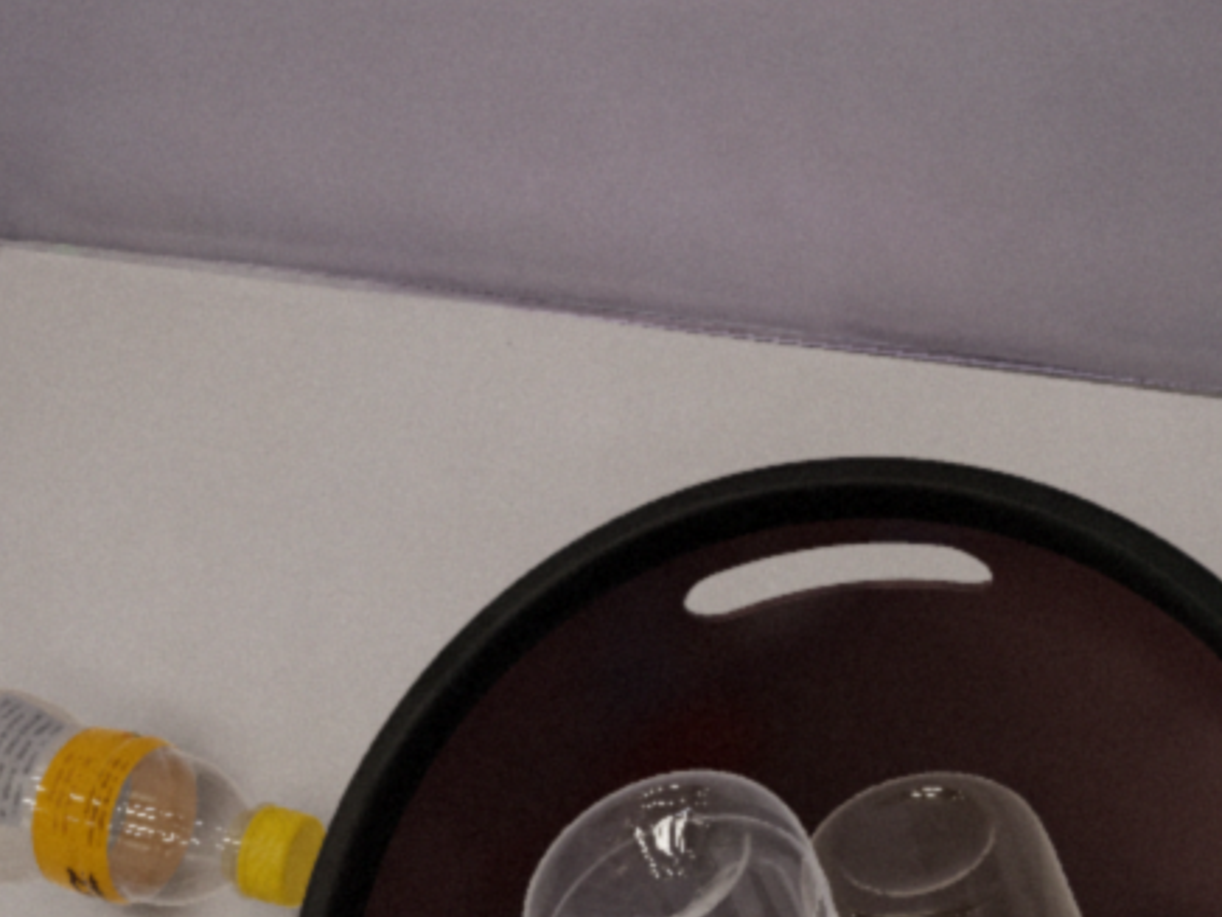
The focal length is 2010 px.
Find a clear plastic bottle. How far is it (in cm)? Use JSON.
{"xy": [54, 780], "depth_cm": 66.8}
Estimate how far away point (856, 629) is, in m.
0.43
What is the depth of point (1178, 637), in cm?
36.9
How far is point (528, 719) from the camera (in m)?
0.42
